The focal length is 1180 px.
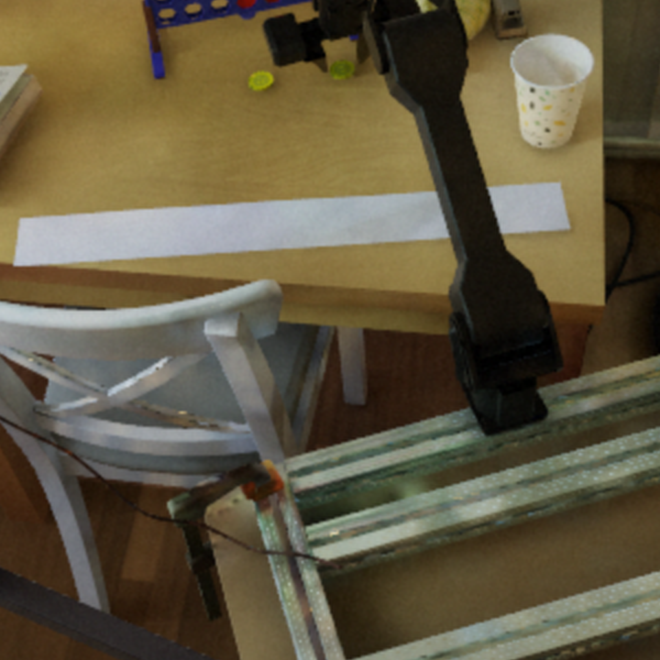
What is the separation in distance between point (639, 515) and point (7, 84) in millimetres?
879

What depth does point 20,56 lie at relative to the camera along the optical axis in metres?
1.568

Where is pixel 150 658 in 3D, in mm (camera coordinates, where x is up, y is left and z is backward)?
(-198, 109, -723)

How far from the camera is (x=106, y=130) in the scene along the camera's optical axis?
147.2 centimetres

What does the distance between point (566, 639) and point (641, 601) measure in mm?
78

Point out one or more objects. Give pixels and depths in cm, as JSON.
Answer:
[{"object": "grey stapler", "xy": [509, 14], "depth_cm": 149.4}, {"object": "white strip", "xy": [298, 229], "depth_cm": 135.6}, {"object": "white speckled paper cup", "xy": [553, 64], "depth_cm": 138.2}]

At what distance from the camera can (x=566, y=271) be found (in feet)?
4.266

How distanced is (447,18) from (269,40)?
375mm

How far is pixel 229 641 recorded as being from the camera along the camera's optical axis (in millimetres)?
1863

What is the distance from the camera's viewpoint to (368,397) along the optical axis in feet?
6.892

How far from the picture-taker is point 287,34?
139.6 centimetres

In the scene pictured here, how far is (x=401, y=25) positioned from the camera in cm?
107.4

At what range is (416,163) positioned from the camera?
1.404 metres

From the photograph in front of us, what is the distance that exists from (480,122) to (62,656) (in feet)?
3.472

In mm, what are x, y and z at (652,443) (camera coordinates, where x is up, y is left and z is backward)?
(-102, -295, -1141)
